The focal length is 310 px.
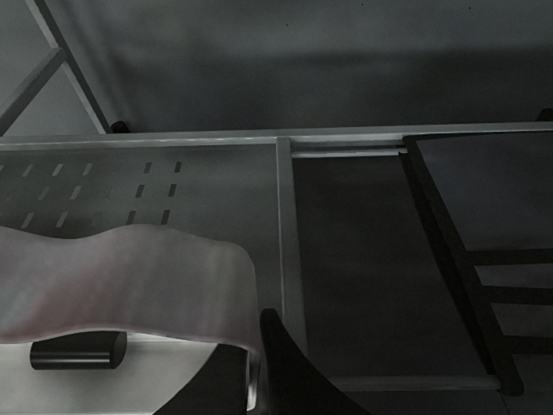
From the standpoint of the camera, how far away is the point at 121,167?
0.394 meters

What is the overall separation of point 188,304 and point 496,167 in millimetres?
419

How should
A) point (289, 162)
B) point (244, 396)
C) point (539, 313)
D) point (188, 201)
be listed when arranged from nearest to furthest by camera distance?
point (244, 396)
point (539, 313)
point (188, 201)
point (289, 162)

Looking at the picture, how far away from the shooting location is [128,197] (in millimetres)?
362

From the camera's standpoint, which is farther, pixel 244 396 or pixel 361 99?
pixel 361 99

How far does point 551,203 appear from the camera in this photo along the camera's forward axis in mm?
338

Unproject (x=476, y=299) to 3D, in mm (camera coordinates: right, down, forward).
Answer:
(172, 79, 274)

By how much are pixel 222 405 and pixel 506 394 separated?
0.877 feet

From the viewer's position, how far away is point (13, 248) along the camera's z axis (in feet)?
0.250

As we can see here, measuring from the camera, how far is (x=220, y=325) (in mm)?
69

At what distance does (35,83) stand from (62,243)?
607 millimetres

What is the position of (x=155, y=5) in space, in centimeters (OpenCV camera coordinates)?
(-25.0, -41.4, 62.1)

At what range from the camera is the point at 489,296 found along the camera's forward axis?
0.905ft

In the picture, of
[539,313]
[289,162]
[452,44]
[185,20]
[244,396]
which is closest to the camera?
[244,396]

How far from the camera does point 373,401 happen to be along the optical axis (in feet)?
1.701

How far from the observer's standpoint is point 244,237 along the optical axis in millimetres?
326

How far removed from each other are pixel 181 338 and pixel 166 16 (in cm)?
74.6

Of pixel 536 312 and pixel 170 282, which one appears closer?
pixel 170 282

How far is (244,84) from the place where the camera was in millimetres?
764

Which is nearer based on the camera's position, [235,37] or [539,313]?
[539,313]

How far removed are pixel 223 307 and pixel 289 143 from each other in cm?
35.0

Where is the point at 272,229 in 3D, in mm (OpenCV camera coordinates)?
(-5, 23, 333)

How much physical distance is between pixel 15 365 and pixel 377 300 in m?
0.597
